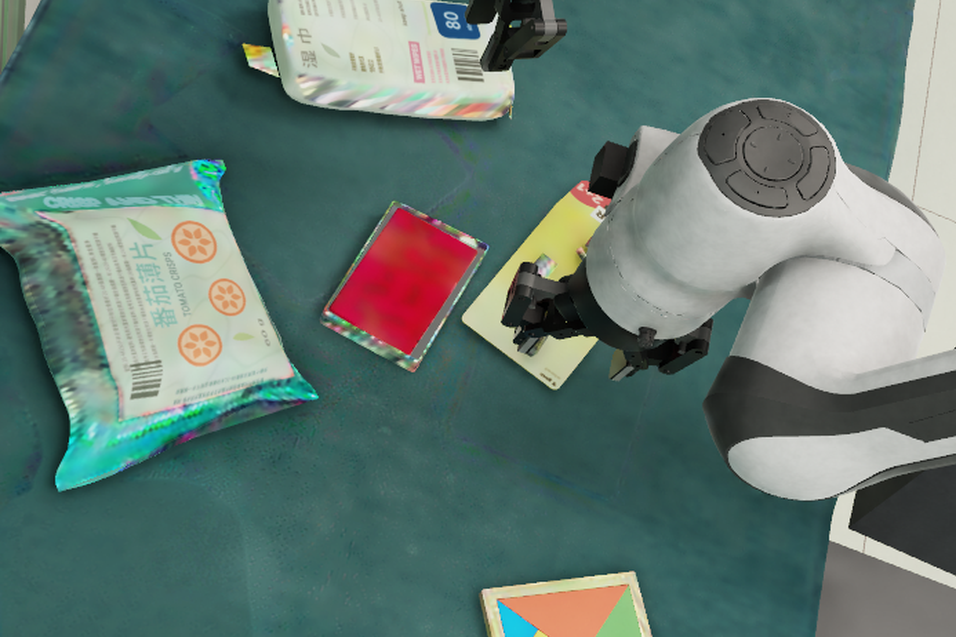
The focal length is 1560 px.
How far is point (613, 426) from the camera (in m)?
1.194
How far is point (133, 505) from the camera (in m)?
1.050
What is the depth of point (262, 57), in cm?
120.5
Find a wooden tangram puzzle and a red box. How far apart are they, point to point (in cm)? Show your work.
Wooden tangram puzzle: pixel (631, 579), depth: about 113.3 cm
Red box: pixel (400, 302), depth: about 116.2 cm
Gap across the image: about 26.4 cm
Depth gap = 116.2 - 113.3 = 2.9 cm
Total distance = sqrt(gap across the image^2 + depth gap^2) = sqrt(26.4^2 + 2.9^2) = 26.6 cm
